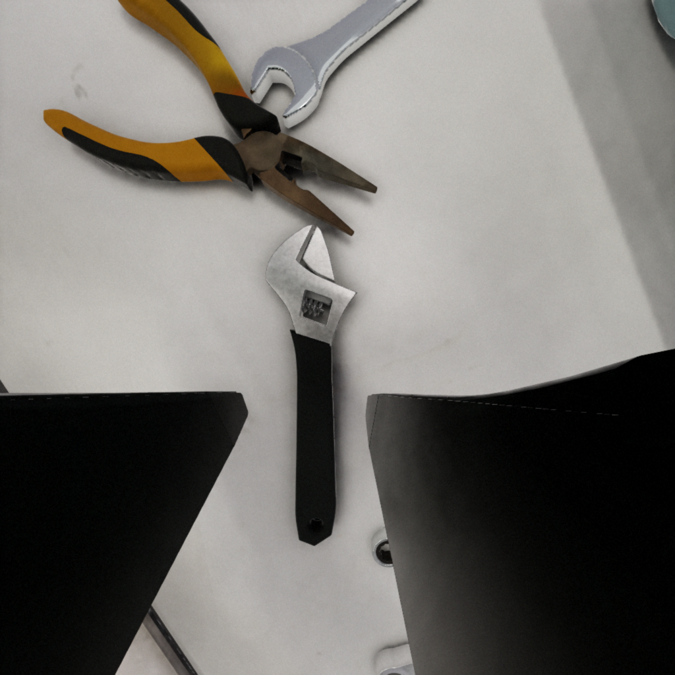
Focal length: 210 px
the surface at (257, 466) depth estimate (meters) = 0.141
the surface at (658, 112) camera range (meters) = 0.117
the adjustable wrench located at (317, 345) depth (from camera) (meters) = 0.122
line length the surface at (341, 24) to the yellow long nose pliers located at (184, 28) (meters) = 0.076
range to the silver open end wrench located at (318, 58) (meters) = 0.110
